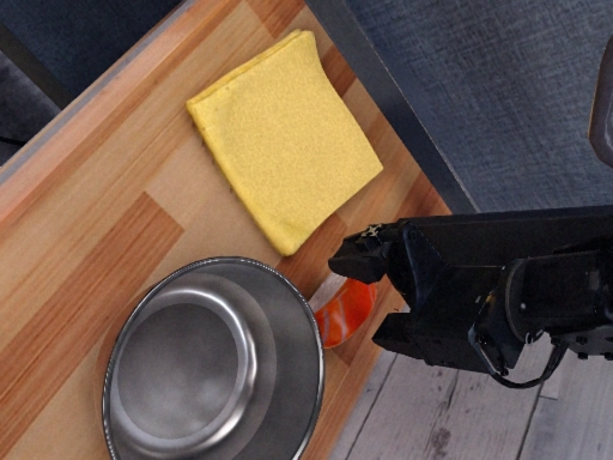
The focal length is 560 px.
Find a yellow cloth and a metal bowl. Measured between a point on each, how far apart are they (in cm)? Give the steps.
Yellow cloth: at (283, 168), depth ≈ 33.0 cm
Metal bowl: at (223, 352), depth ≈ 30.2 cm
Offset across the image ≈ 10.8 cm
Depth offset = 33.0 − 30.2 = 2.8 cm
Total distance = √(offset across the image² + depth offset²) = √(10.8² + 2.8²) = 11.2 cm
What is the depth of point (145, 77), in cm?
28.4
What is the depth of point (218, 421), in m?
0.298
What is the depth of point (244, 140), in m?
0.314
